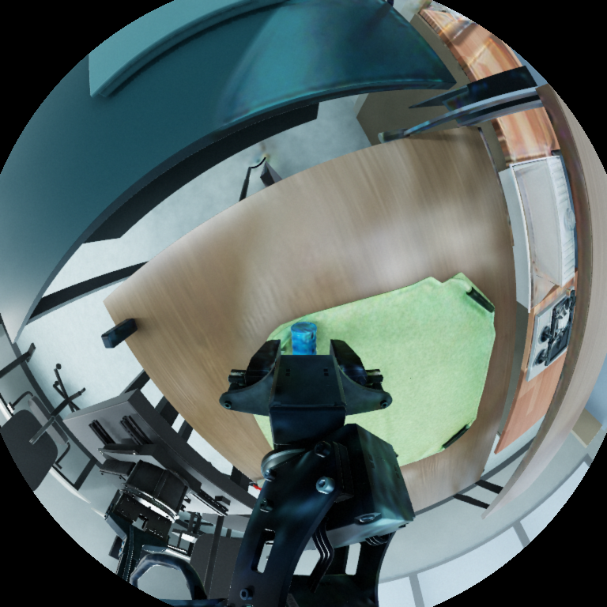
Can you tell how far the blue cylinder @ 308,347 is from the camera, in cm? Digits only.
18.5

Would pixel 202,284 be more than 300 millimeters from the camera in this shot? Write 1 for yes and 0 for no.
0

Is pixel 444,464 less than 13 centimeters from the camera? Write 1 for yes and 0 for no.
0

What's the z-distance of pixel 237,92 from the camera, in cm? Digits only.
12.7

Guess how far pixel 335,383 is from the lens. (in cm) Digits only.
8.5

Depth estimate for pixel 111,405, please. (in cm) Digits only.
28.1

